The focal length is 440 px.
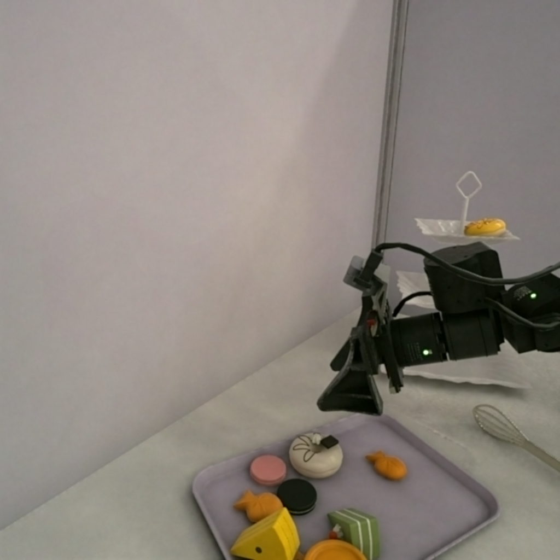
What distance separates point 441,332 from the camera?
0.488 metres

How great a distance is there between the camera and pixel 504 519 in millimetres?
498

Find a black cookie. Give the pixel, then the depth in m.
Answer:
(298, 500), 0.500 m

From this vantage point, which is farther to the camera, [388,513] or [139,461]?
[139,461]

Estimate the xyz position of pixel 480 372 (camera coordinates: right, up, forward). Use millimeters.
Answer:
(369, -170, 809)

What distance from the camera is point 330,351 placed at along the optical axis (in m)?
0.884

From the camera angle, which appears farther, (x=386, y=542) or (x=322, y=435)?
(x=322, y=435)

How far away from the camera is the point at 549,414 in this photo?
695mm

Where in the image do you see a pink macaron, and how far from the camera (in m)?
[266, 468], 0.548 m

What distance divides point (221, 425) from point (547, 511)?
1.392ft

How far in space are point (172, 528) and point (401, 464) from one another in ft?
0.927

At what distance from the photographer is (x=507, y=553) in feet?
1.502

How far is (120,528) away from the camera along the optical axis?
47.6cm

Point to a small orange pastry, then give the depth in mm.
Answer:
(395, 471), 543 mm

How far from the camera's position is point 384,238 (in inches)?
44.17

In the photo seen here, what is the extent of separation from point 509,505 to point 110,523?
45.8 centimetres

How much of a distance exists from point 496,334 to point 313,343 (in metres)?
0.487

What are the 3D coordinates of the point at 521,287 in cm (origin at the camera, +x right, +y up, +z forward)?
(26.9, -0.9, 49.0)

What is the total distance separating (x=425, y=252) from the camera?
16.53 inches

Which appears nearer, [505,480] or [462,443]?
[505,480]
